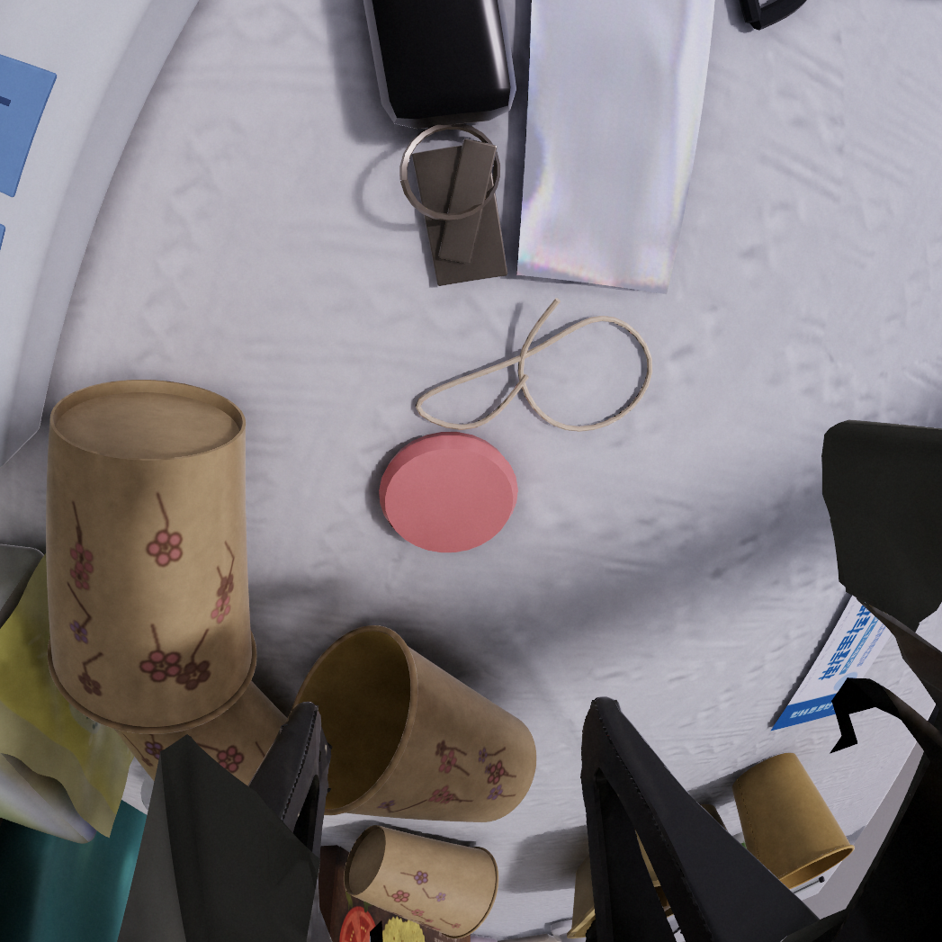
A grasp on the pink round disc requires a jaw opening of about 4.0 cm.
The vector from the white strip located at x=613, y=60 to the brown printed paper cup located at x=124, y=514 has a length of 15.3 cm.
In camera coordinates, the brown printed paper cup located at x=124, y=514 has a depth of 11.4 cm.
